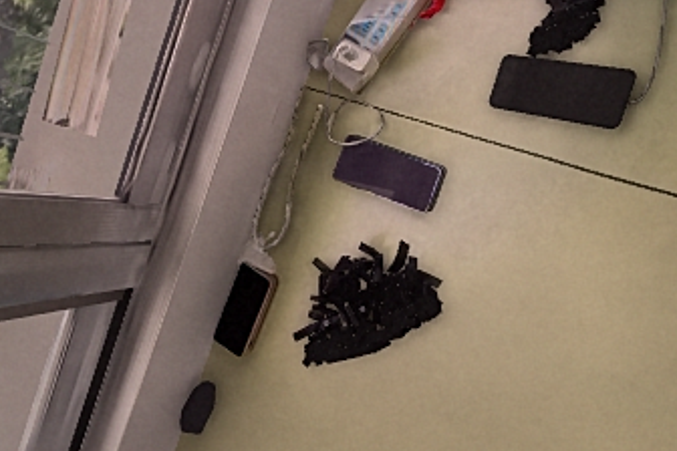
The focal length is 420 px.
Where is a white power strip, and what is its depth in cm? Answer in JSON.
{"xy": [381, 17], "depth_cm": 62.4}
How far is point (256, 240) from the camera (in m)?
0.718
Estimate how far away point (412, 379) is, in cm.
58.6
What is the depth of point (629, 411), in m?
0.471
